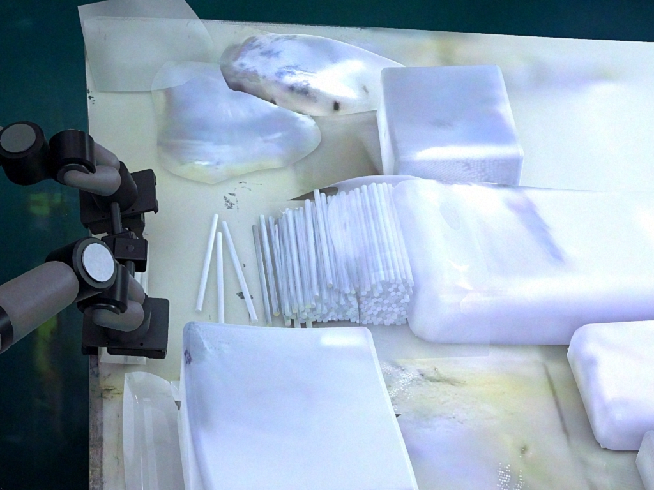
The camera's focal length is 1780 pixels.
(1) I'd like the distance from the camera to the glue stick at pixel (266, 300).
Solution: About 2.34 meters
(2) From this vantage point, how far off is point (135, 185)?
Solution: About 2.32 meters
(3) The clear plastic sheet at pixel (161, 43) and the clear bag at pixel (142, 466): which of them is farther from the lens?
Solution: The clear plastic sheet
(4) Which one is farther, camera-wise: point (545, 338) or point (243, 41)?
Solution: Point (243, 41)
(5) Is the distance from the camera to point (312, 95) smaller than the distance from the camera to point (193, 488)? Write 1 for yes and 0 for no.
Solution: 0
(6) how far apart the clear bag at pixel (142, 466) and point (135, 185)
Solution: About 0.44 meters
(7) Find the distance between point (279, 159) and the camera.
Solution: About 2.59 meters
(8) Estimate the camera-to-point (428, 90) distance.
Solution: About 2.61 meters
